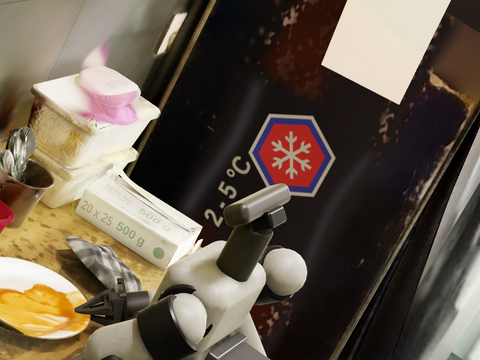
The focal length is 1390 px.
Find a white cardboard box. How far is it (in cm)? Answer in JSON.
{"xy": [134, 225], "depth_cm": 311.6}
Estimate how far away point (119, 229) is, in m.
3.13
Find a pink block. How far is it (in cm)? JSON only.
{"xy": [98, 82], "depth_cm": 318.6}
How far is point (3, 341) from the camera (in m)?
2.59
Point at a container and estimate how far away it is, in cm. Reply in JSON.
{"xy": [55, 110], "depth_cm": 305.0}
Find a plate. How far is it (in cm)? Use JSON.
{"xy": [1, 296], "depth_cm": 270.8}
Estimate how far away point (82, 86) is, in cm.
318.7
